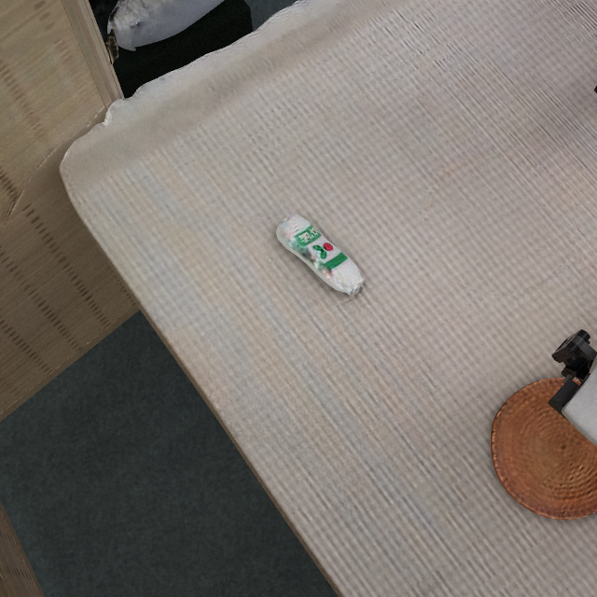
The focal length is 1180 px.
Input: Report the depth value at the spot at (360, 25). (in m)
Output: 1.48 m
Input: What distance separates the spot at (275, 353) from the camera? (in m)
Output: 1.36 m
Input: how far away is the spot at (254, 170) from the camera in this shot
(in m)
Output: 1.43 m
